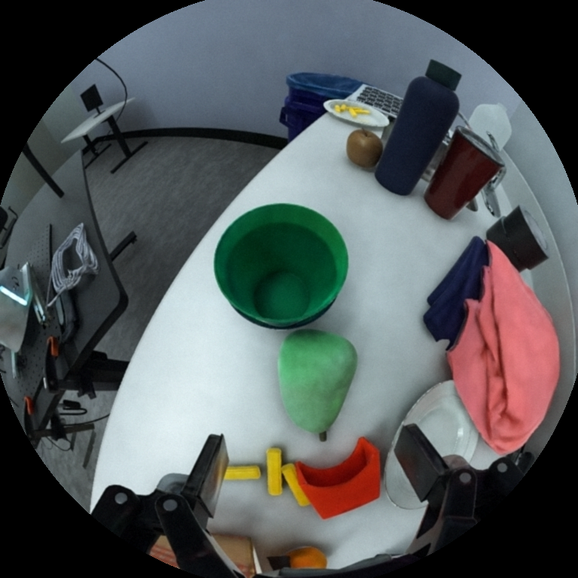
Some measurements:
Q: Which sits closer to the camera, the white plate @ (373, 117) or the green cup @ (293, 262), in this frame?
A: The green cup.
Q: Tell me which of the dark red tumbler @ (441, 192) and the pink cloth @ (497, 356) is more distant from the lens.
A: The dark red tumbler.
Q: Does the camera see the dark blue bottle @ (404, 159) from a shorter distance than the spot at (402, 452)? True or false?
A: False.
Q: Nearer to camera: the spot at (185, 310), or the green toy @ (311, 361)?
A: The green toy @ (311, 361).
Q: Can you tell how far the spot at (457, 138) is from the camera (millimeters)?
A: 157 mm.
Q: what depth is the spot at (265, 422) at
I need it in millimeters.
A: 164 mm.
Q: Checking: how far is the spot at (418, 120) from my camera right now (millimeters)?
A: 159 mm.
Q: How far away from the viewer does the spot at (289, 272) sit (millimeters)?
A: 197 mm.
